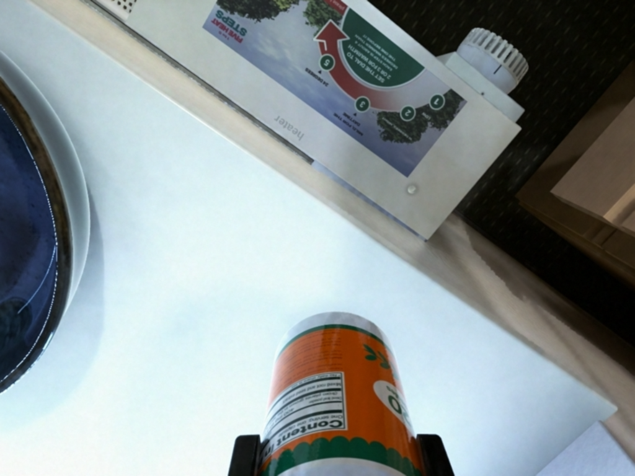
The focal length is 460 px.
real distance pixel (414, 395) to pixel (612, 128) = 34.6 cm
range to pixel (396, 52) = 35.2 cm
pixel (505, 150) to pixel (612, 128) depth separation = 54.2 cm
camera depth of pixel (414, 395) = 26.0 cm
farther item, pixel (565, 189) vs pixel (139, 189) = Pixel (565, 189)
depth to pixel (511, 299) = 45.0 cm
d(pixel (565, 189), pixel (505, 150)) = 57.4 cm
